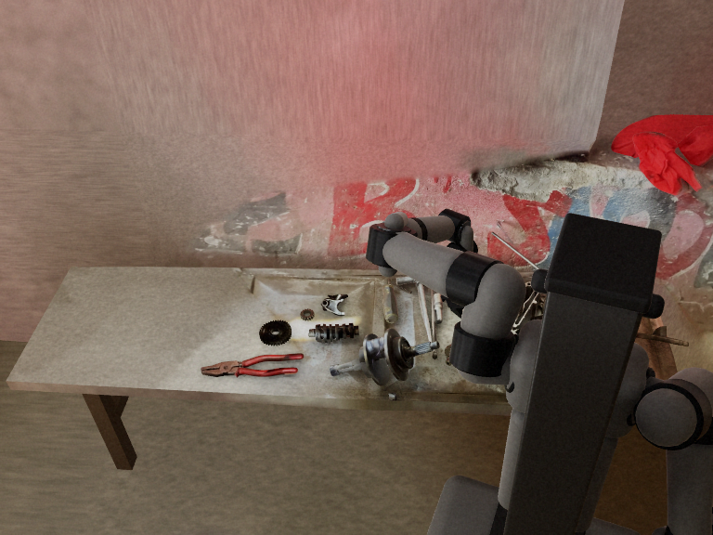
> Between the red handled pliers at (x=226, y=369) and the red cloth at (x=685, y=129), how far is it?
1.28 m.
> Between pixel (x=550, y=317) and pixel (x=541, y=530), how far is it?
0.45 m.
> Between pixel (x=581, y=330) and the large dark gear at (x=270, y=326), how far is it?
1.03 m.
